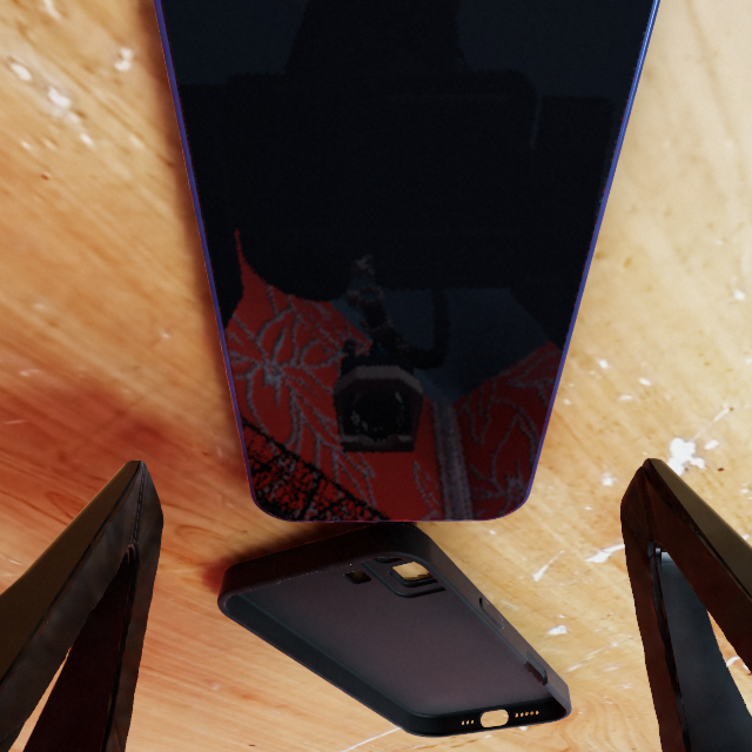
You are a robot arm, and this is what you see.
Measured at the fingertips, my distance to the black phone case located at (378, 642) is 14.0 centimeters.
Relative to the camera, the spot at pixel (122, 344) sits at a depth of 14.8 centimeters.
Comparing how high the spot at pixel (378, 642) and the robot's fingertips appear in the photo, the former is lower.
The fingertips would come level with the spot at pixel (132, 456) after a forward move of 3.4 centimeters.
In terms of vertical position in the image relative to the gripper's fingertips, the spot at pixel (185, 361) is further up.
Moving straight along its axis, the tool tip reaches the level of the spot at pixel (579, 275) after 2.6 centimeters.
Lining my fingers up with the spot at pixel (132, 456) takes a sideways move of 6.8 centimeters left.
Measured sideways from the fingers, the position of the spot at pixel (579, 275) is 3.4 centimeters right.
